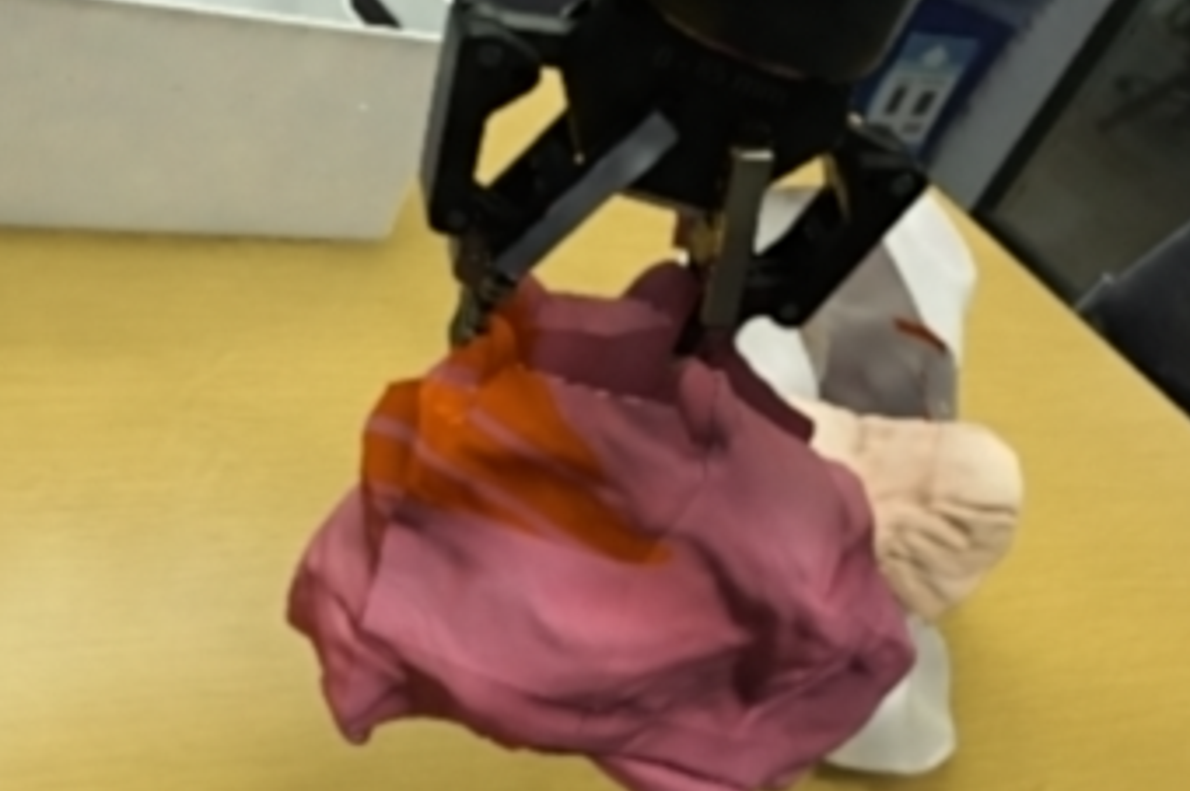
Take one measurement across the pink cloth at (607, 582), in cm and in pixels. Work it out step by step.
True size ≈ 15.4 cm
Opposite edges: (440, 720), (810, 416)
Apparent size = sqrt((810 - 440)^2 + (720 - 416)^2) = 479 px
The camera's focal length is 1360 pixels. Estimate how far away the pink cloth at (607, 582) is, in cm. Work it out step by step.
Depth = focal length * true size / apparent size = 1360 * 15.4 / 479 = 43.7 cm
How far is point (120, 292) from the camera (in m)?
0.82
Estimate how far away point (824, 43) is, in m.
0.32
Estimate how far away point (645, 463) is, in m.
0.40
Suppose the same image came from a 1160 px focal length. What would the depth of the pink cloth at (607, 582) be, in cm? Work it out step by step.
Depth = focal length * true size / apparent size = 1160 * 15.4 / 479 = 37.3 cm
